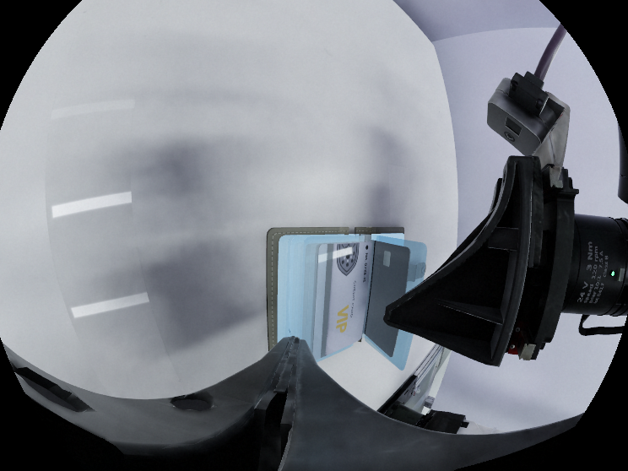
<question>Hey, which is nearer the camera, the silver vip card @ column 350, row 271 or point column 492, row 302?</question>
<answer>Point column 492, row 302</answer>
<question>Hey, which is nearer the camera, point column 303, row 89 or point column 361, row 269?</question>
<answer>Point column 303, row 89</answer>
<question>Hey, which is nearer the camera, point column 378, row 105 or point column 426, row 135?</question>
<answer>Point column 378, row 105</answer>
